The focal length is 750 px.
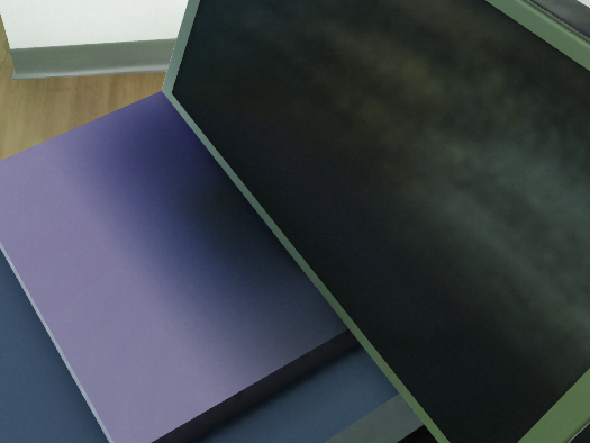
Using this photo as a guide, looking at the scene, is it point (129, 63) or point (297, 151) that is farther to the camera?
point (129, 63)

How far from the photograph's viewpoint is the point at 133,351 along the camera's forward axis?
19.99 inches

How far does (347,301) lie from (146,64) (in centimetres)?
168.4

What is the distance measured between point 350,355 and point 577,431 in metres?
0.169

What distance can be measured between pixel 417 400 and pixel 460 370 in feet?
0.144

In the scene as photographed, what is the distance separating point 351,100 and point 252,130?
106 mm

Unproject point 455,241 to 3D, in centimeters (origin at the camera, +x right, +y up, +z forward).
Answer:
(8.9, -1.1, 45.3)

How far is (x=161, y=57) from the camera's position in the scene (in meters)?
2.064

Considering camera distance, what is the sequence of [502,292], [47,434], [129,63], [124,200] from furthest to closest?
[129,63] > [124,200] > [47,434] > [502,292]

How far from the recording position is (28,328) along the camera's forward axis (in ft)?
1.768

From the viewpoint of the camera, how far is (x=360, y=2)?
474mm

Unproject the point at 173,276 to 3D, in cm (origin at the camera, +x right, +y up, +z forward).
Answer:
(-9.0, -4.0, 55.0)

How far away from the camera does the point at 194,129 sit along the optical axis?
0.634 metres

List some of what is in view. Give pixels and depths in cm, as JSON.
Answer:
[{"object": "screen", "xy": [426, 106], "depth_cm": 45.2}]

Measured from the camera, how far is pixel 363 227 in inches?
19.91

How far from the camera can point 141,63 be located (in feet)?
6.786

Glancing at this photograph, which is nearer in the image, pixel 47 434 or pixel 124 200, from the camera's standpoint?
pixel 47 434

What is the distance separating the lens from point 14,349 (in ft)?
1.729
